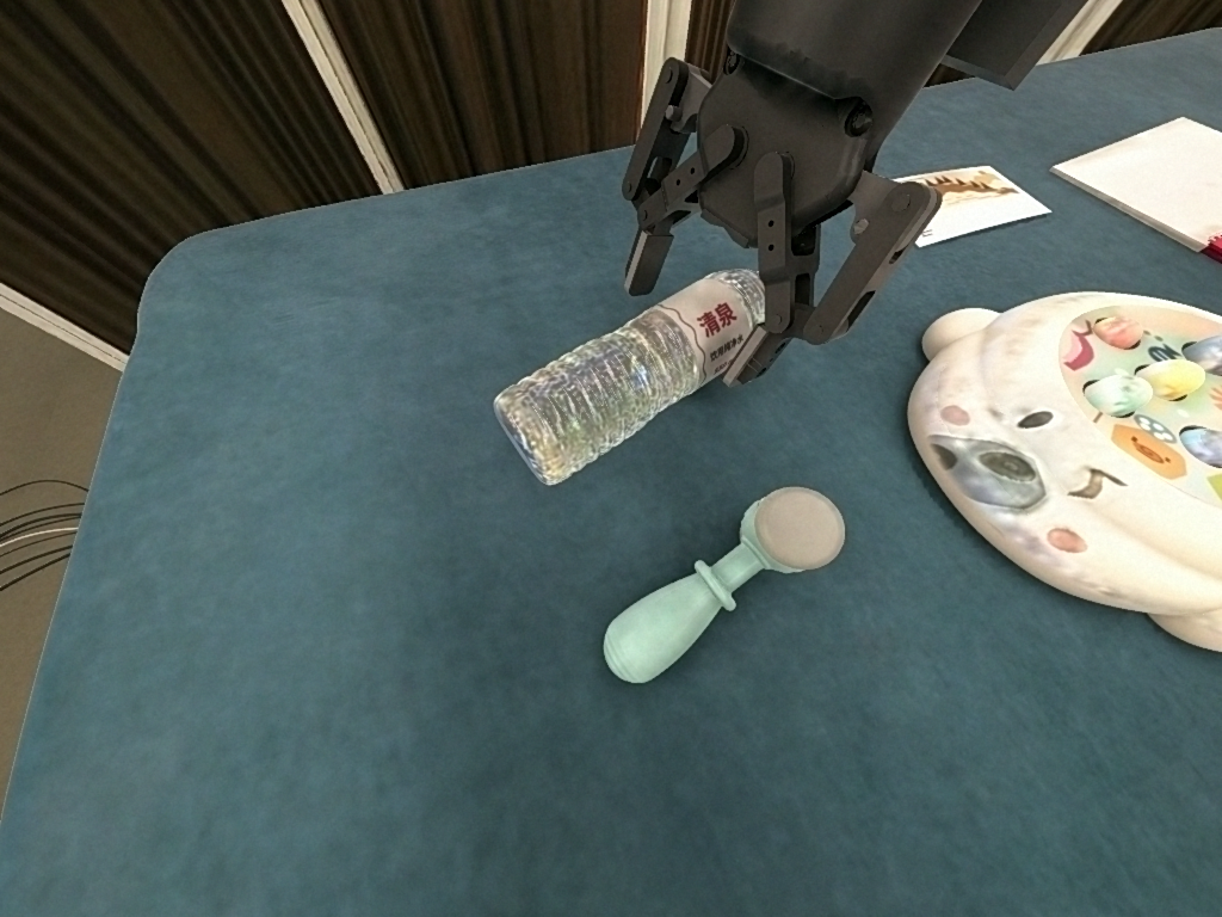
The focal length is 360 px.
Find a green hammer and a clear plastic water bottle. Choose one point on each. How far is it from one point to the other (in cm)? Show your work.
Green hammer: at (659, 632), depth ≈ 16.7 cm
Clear plastic water bottle: at (554, 432), depth ≈ 18.8 cm
Gap across the image ≈ 10.7 cm
Depth gap = 18.8 - 16.7 = 2.1 cm
Distance = sqrt(gap across the image^2 + depth gap^2) = sqrt(10.7^2 + 2.1^2) = 10.9 cm
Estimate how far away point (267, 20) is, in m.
0.506
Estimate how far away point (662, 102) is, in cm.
17.5
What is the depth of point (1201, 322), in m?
0.220
